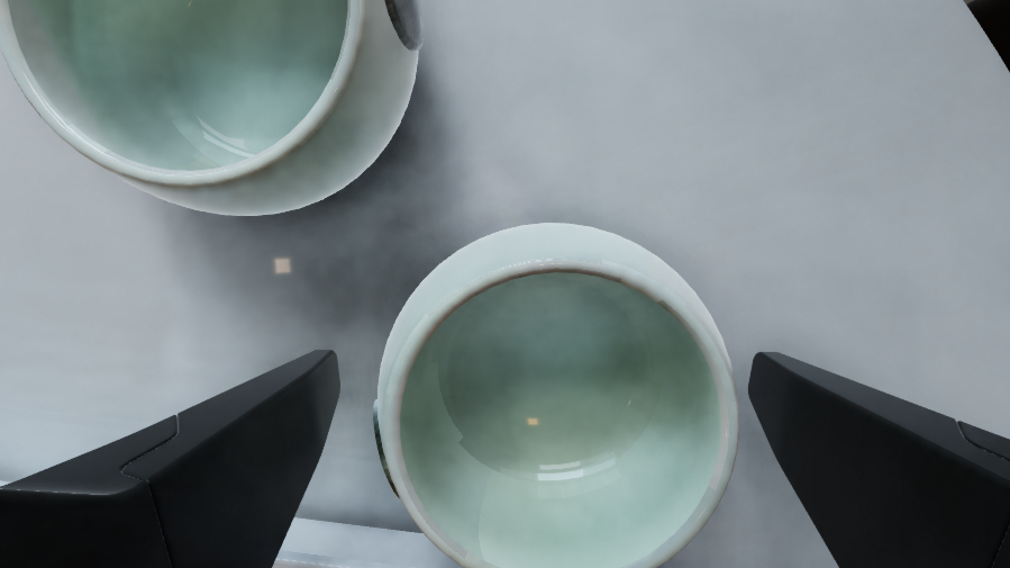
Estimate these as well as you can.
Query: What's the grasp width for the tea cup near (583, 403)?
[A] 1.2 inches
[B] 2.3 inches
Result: B
